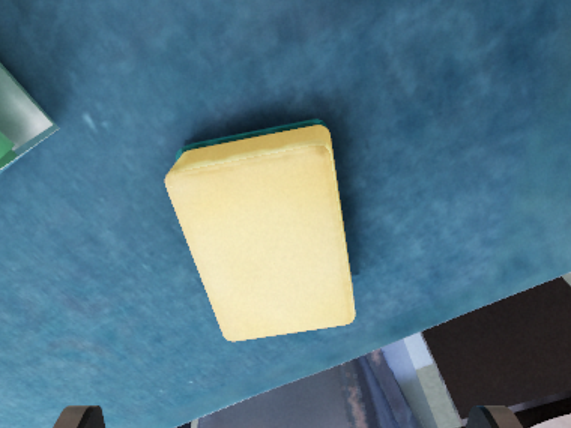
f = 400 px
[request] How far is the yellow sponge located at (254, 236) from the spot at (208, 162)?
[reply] About 4.1 cm apart.
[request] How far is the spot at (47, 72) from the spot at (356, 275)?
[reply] About 19.7 cm apart.
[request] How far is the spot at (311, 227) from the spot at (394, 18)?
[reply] About 9.8 cm apart.
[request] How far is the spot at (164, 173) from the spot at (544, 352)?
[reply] About 34.4 cm apart.
